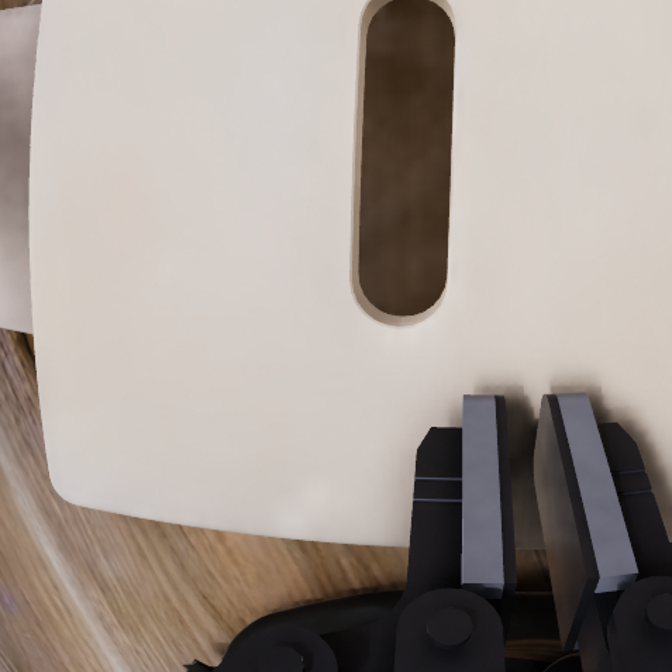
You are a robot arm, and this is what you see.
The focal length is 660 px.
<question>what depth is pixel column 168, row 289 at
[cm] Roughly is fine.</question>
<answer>~12 cm</answer>
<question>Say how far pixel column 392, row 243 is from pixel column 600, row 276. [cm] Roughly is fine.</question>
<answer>~11 cm</answer>
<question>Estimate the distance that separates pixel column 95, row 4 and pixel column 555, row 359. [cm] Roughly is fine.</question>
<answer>~11 cm</answer>
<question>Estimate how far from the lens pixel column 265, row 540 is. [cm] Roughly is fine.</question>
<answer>~26 cm</answer>
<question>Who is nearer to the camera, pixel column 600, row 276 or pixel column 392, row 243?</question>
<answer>Pixel column 600, row 276</answer>
